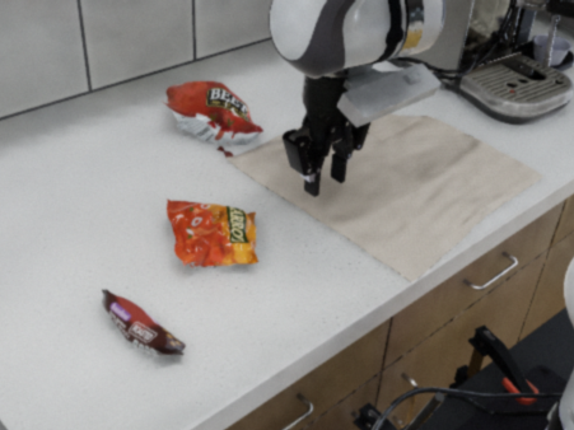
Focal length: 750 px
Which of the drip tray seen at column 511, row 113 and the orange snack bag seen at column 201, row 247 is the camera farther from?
The drip tray lies farther out.

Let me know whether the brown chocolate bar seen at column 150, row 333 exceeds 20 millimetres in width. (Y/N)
Y

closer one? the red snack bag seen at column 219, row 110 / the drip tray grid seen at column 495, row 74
The red snack bag is nearer the lens.

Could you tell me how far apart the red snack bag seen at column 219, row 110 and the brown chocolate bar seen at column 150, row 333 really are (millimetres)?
Around 416 millimetres, point to point.

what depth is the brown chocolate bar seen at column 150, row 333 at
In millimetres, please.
Looks like 778 millimetres.

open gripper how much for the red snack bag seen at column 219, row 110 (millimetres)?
Something like 87 millimetres.

